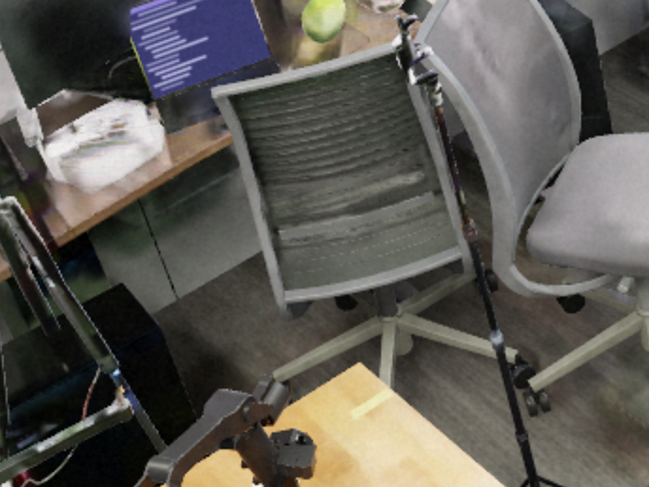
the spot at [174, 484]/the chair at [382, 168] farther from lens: The chair at [382, 168].
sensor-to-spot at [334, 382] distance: 3.25 meters.
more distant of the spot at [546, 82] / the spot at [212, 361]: The spot at [212, 361].
